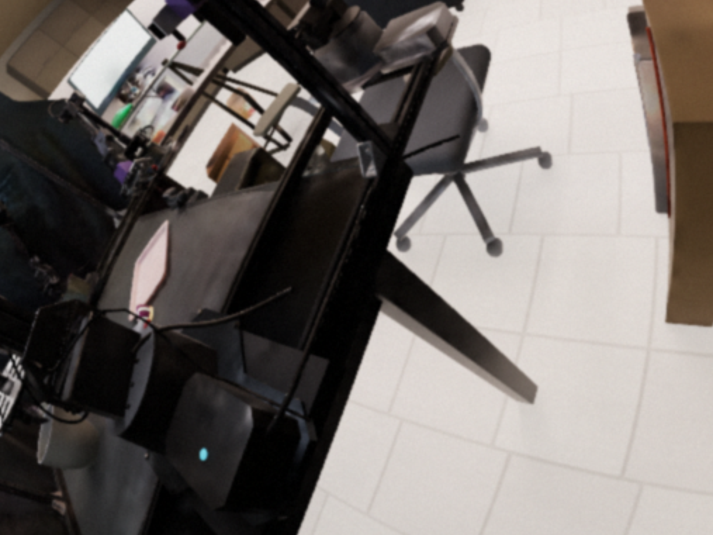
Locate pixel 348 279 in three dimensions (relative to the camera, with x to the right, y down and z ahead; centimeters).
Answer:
(-0.8, 1.1, 36.9)

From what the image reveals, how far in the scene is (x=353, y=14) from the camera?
1.555ft

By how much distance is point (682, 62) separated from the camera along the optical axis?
34.0 centimetres

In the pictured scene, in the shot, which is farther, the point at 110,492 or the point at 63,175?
the point at 63,175

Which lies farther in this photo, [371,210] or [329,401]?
[371,210]

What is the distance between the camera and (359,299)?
1.227ft

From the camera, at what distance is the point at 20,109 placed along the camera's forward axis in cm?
95.9

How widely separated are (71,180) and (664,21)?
1625mm

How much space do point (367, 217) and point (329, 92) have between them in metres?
0.124

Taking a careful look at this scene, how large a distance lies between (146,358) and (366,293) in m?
0.218

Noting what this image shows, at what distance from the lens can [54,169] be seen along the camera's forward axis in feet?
3.515

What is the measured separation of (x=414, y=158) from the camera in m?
0.924

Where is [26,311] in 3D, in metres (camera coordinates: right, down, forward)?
(-0.296, 0.037, 0.268)

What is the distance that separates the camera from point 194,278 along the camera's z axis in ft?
1.992

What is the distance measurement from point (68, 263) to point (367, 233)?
1.330m

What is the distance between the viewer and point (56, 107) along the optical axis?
1.083 m
